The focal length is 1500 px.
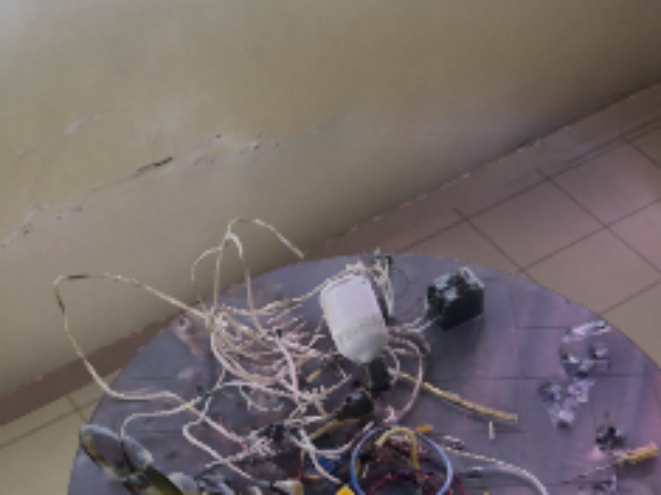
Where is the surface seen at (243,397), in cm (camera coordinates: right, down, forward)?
(-13.4, 23.1, 229.2)

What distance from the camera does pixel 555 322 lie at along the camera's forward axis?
7.917ft

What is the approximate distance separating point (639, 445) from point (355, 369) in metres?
0.45

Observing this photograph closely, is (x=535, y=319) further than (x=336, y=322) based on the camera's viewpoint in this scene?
Yes

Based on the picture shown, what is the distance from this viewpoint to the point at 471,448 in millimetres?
2225

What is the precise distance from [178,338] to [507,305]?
53.7cm

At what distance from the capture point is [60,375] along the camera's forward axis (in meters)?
3.18

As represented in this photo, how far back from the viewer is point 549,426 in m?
2.26

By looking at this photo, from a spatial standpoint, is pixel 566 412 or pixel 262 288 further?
pixel 262 288

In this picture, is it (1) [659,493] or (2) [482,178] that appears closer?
(1) [659,493]

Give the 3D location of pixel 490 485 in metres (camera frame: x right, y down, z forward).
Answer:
(0.234, 0.347, 2.177)

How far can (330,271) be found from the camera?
2.49 metres

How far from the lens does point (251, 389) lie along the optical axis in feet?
7.56

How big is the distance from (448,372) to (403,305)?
0.523 feet

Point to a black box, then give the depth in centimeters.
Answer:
(445, 299), 235.8 centimeters

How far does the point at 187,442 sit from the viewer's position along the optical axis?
2228 mm

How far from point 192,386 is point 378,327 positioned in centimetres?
30.6

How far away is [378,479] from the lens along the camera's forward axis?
218.2 centimetres
